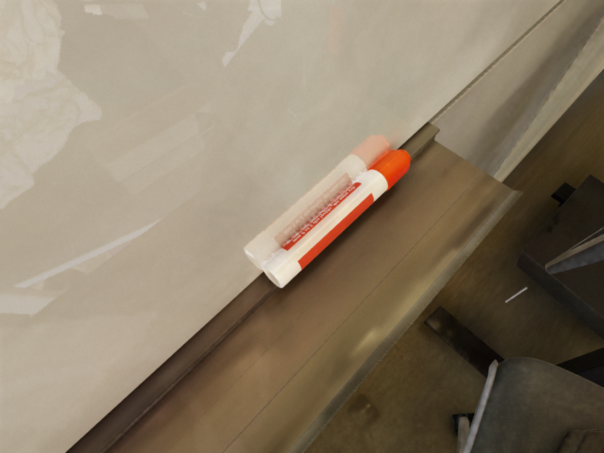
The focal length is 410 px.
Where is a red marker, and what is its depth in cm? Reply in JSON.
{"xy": [291, 253], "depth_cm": 22.3}
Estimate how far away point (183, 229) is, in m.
0.15
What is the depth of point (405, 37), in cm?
18.2
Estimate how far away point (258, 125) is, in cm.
14.2
